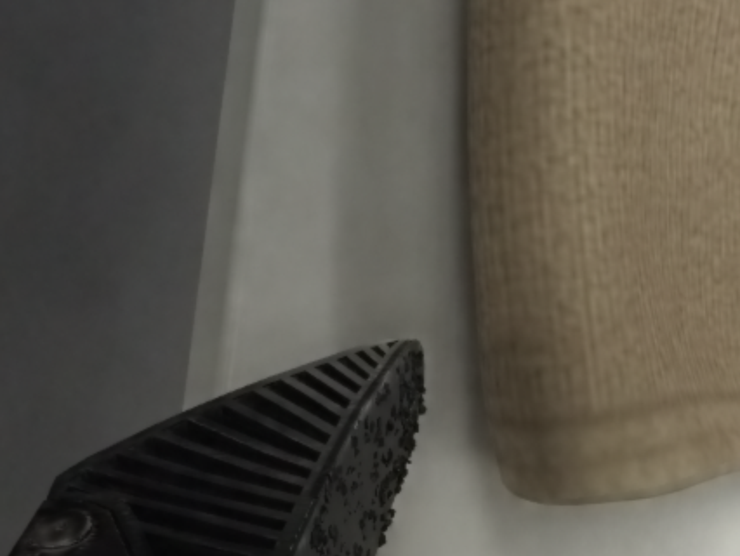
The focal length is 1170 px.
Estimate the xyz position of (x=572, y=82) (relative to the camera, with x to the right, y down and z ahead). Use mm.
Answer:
(30, -29, 172)

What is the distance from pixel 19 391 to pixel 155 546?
853mm

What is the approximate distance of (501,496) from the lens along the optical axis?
7.82 inches

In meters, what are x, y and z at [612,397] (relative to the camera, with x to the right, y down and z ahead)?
(0.036, 0.018, 0.172)

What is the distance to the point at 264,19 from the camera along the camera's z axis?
18.3 centimetres

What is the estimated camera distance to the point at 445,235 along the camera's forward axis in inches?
7.62

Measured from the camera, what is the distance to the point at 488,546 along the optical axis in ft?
0.65

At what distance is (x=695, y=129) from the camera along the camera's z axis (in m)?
0.20

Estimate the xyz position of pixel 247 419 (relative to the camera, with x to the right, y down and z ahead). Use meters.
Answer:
(-0.013, 0.015, 0.137)

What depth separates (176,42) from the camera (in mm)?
964

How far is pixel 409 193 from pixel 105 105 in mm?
793

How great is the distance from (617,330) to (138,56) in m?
0.83

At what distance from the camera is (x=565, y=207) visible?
0.566ft

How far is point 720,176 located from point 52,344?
2.625ft

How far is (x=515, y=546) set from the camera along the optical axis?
0.656ft

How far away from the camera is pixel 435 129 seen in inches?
7.57
